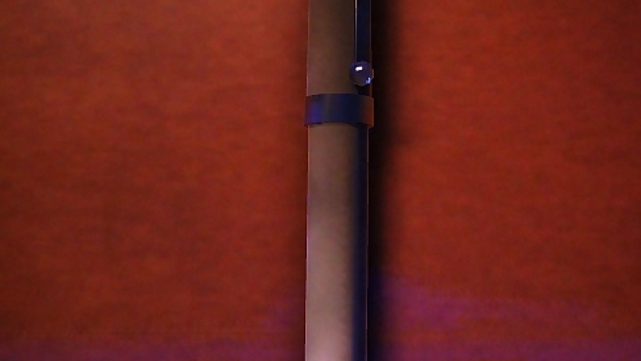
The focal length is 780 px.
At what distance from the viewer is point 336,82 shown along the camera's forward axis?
0.110 m

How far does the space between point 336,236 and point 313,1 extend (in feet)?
0.111

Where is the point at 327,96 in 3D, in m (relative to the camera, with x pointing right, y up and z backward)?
(0.001, 0.012, -0.110)

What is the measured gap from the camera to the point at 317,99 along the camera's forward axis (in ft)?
0.364

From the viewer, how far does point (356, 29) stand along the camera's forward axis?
0.359ft

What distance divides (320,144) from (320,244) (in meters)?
0.014

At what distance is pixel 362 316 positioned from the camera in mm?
111

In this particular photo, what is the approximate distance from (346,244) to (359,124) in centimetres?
1.7

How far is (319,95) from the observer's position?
111 mm

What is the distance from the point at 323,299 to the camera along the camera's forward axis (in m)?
0.110

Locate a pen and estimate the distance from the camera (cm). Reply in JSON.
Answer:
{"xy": [342, 127], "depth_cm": 11.0}

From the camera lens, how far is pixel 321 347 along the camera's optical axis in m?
0.109

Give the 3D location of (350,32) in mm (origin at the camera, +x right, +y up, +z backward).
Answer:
(4, 21, -111)

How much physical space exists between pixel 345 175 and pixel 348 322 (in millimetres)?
20

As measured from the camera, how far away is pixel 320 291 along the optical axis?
11.0cm
